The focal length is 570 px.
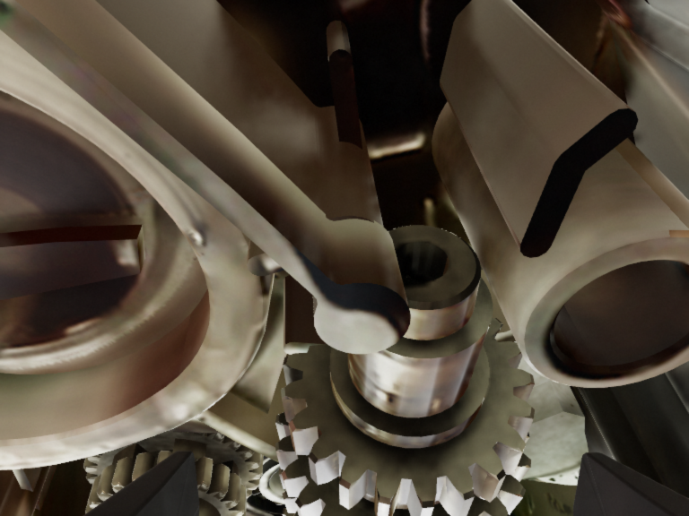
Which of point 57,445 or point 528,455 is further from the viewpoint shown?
point 528,455

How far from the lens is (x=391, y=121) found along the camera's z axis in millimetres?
95

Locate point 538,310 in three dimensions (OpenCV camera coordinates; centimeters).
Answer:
(2.1, 0.6, 6.0)

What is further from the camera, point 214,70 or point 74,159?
point 74,159

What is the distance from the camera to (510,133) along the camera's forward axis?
0.201 feet

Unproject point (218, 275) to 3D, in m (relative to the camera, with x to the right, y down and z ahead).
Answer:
(-0.022, 0.003, 0.098)

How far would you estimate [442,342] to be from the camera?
2.96 inches

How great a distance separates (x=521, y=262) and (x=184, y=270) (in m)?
0.08

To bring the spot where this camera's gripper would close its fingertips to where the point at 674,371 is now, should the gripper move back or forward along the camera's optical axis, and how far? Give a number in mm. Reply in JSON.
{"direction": "forward", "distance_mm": 30}

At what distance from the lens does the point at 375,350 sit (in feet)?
0.21

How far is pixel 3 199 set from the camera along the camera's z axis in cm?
10.8

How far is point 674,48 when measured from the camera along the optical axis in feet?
0.22

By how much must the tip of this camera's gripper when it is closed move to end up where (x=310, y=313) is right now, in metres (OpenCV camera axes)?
(-0.014, -0.029, 0.006)

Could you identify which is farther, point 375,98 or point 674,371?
point 674,371

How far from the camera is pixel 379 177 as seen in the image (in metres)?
0.10

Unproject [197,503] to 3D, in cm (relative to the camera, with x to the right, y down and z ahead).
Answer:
(-2.6, 4.4, 10.1)

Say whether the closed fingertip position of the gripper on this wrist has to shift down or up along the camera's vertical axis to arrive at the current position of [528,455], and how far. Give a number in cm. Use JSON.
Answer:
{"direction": "down", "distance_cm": 2.9}

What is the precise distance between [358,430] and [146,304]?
6.2cm

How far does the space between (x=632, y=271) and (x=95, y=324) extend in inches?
4.37

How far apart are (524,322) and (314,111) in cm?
4.8

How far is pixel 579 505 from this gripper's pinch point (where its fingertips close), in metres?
0.03

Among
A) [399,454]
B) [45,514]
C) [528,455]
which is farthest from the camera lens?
[528,455]

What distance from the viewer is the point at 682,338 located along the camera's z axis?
6.5 cm

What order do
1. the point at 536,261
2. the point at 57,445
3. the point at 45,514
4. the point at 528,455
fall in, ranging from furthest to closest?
the point at 528,455 → the point at 45,514 → the point at 57,445 → the point at 536,261

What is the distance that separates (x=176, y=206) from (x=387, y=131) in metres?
0.04

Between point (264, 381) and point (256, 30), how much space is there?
8.0 centimetres

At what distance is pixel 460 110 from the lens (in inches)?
3.11
